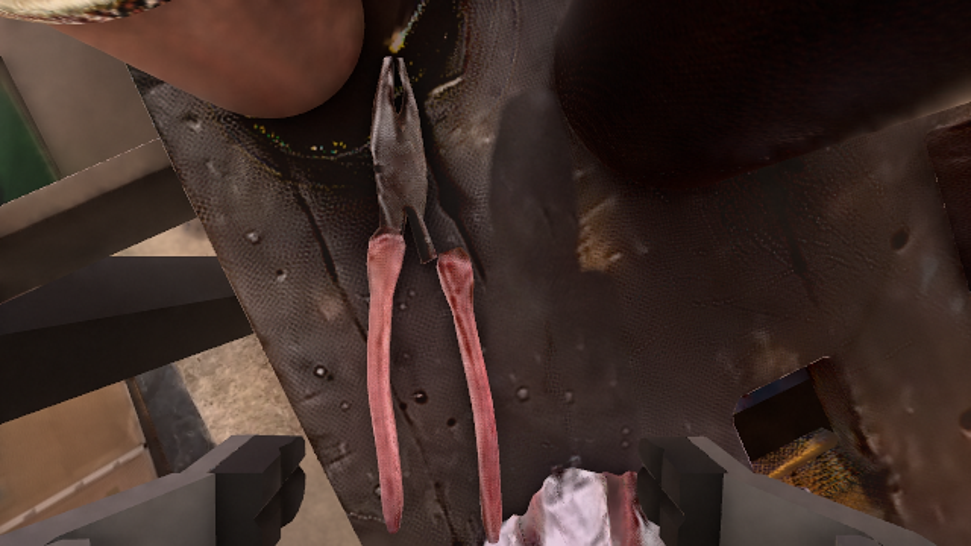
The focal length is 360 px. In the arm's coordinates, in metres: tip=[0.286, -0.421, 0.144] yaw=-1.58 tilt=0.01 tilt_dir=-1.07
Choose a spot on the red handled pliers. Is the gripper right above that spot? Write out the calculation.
Red handled pliers: pixel (390, 147)
Spot straight below the gripper: (471, 360)
Error right in the picture ≈ -0.041 m
Error up in the picture ≈ 0.101 m
Picture right, in the arm's axes = (cos(yaw), sin(yaw)) = (cos(-1.58), sin(-1.58)) = (-0.009, -1.000)
Picture up, in the arm's axes = (-sin(yaw), cos(yaw)) = (1.000, -0.009)
Move = error right * picture right + error up * picture up = -0.041 * (-0.009, -1.000) + 0.101 * (1.000, -0.009) = (0.101, 0.040) m
Goal = tip + move = (0.286, -0.421) + (0.101, 0.040) = (0.387, -0.381) m
Length of the move = sqrt(0.101^2 + 0.040^2) = 0.109 m
Lined up (within 0.02 m)? 0.109 >= 0.02, so no
